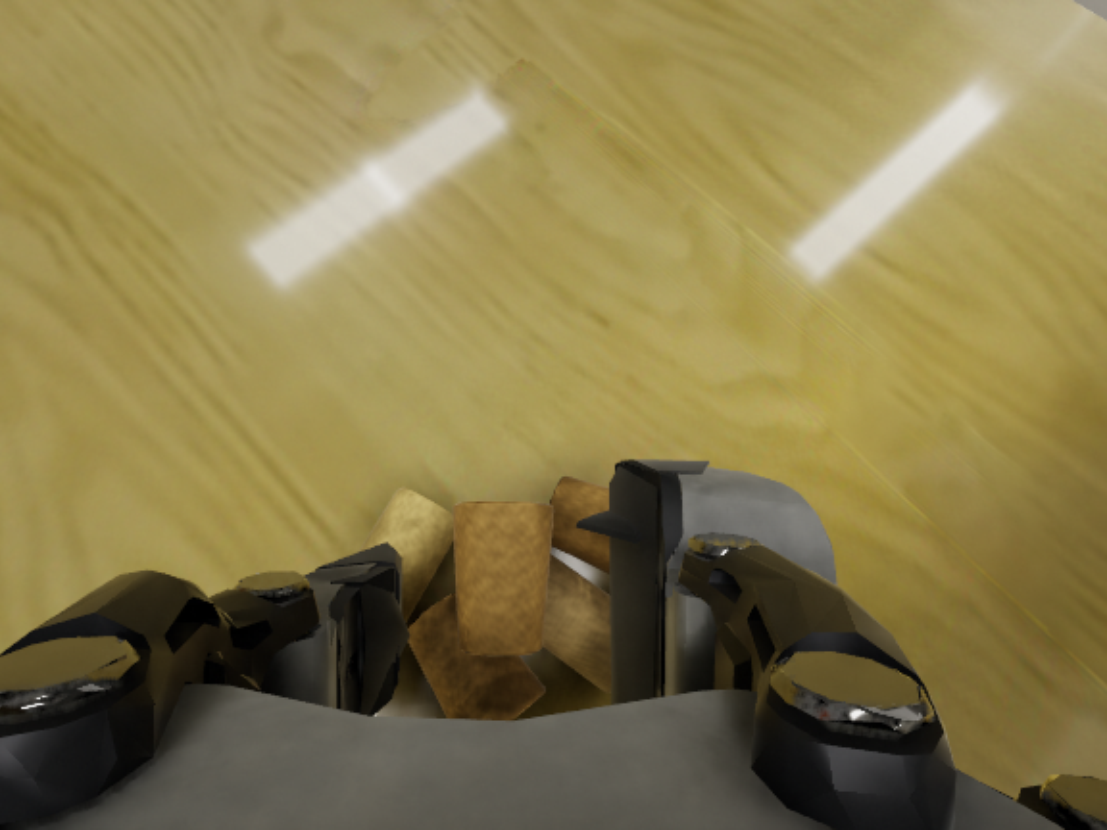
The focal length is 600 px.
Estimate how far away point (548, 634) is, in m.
0.140
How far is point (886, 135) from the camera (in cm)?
20.9
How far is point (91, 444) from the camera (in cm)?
17.1
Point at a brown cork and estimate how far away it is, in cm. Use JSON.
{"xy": [487, 596], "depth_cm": 12.1}
